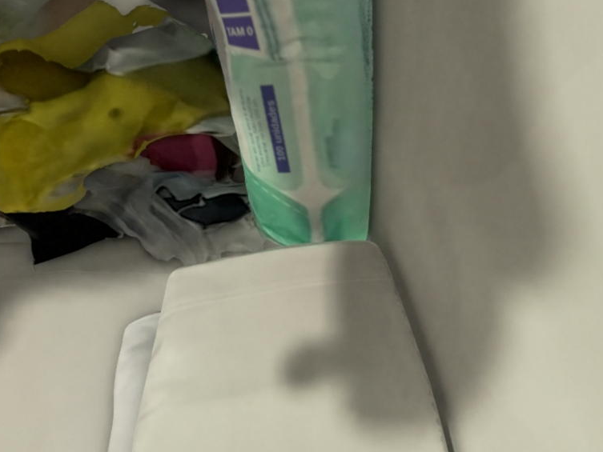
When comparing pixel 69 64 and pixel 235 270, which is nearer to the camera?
pixel 235 270

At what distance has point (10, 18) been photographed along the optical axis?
0.267m

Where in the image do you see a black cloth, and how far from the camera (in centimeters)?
(48,229), 37.6 centimeters

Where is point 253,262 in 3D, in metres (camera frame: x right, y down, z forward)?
(-0.037, 0.028, 0.299)

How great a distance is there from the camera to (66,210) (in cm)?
37.6

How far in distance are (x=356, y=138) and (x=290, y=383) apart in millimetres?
180

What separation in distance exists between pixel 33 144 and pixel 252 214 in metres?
0.186

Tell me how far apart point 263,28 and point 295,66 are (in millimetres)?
28

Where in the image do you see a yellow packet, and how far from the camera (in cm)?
(19, 123), 31.3 cm

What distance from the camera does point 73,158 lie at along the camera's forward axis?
1.116 ft

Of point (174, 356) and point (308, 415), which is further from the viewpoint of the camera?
point (174, 356)

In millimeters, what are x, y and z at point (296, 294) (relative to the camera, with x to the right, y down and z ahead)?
(-4, 47, 268)

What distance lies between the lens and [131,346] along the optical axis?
30.9 cm

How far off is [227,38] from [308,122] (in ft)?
0.244

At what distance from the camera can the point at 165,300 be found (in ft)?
0.956

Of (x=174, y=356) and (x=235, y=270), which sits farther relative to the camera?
(x=235, y=270)

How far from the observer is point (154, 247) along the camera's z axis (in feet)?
1.282

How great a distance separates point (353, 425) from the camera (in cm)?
21.0

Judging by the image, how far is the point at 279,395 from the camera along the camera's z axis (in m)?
0.223
